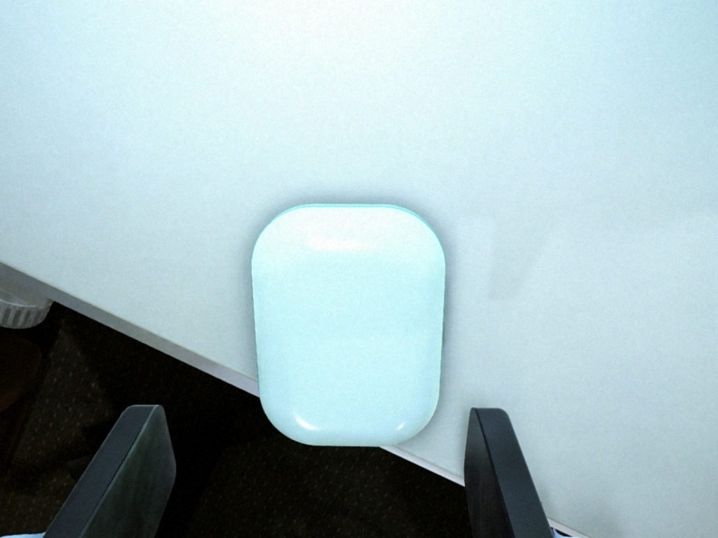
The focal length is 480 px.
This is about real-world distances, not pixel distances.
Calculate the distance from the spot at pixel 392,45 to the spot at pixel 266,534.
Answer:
approx. 48.2 inches
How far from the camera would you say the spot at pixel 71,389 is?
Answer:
approx. 40.0 inches
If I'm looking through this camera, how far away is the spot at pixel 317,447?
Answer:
approx. 41.0 inches
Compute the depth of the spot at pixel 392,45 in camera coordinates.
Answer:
approx. 4.3 inches
